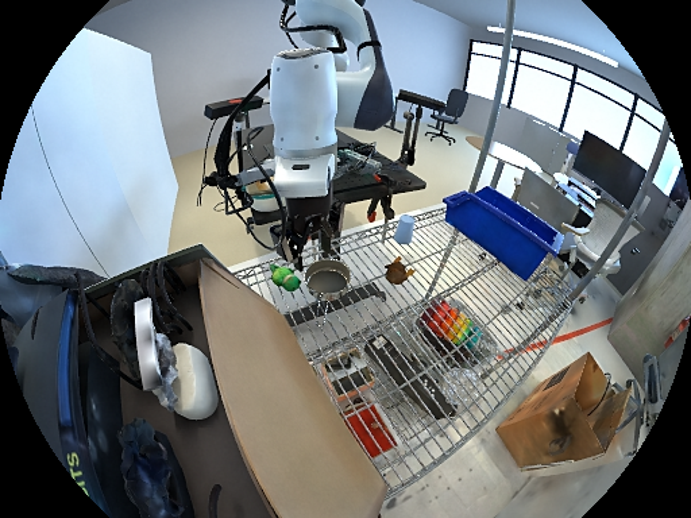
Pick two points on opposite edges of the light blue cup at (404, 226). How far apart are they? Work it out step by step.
Real size ≈ 7.6 cm
Endpoints: (402, 244), (406, 214)
Apparent size = sqrt((406 - 402)^2 + (244 - 214)^2) = 30 px
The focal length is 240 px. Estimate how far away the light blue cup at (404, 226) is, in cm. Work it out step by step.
Distance = focal length * real size / apparent size = 240 * 7.6 / 30 = 60.8 cm
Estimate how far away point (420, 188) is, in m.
0.797
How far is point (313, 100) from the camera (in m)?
0.231
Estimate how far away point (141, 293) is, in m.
0.192
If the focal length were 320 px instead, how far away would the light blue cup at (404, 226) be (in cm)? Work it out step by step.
Distance = focal length * real size / apparent size = 320 * 7.6 / 30 = 81.1 cm
